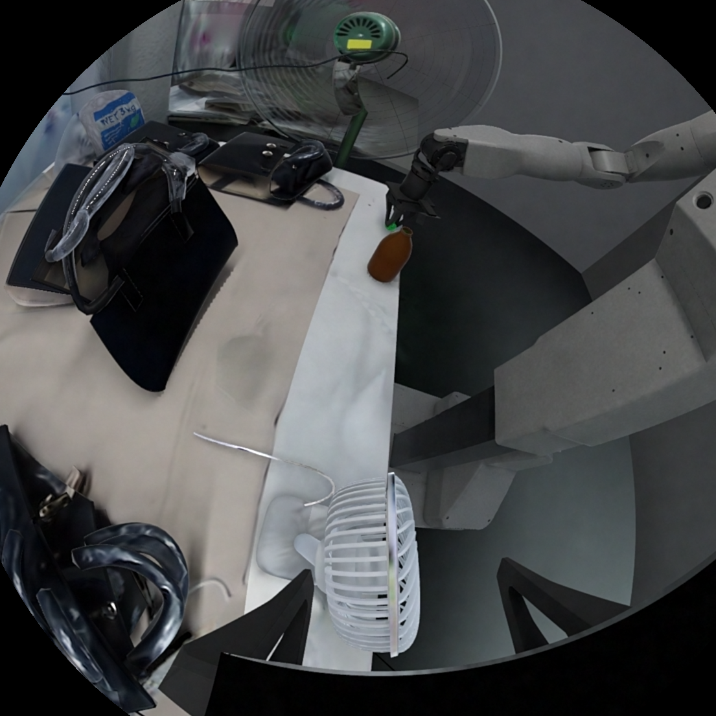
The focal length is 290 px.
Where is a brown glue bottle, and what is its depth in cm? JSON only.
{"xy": [395, 245], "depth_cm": 46.9}
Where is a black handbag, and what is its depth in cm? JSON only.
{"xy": [150, 258], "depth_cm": 24.7}
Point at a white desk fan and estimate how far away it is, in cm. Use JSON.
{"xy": [295, 525], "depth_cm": 30.0}
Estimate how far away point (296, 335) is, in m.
0.429
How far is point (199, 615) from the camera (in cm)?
22.1
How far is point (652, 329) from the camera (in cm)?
26.1
